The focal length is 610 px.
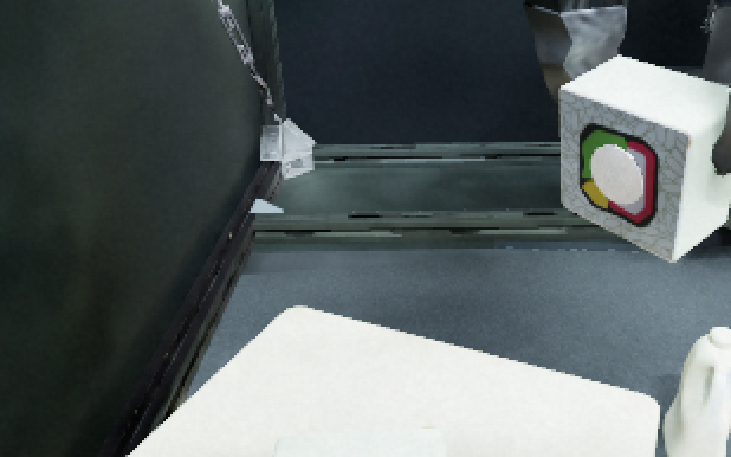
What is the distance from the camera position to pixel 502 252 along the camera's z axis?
1.612 feet

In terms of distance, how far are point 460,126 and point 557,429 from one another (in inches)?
22.00

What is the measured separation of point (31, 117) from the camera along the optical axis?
0.280 metres

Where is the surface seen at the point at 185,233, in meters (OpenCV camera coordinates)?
(-0.122, 0.006, 0.447)

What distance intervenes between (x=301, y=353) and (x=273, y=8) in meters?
0.481

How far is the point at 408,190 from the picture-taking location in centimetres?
61.4

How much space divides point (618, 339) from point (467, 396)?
229 millimetres

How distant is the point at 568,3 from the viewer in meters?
0.145

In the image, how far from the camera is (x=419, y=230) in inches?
20.37

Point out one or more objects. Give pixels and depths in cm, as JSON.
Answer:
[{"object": "toy detergent jug", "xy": [706, 368], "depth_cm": 26.9}, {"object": "sushi slice", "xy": [642, 192], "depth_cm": 13.9}]

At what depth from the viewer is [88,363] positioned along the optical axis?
0.312 metres

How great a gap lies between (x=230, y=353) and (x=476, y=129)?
42.4 cm

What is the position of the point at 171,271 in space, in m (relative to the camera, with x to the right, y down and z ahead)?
(-0.124, 0.030, 0.419)

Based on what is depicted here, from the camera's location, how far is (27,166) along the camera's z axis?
0.901 ft

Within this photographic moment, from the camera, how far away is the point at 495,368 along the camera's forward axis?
0.668 feet
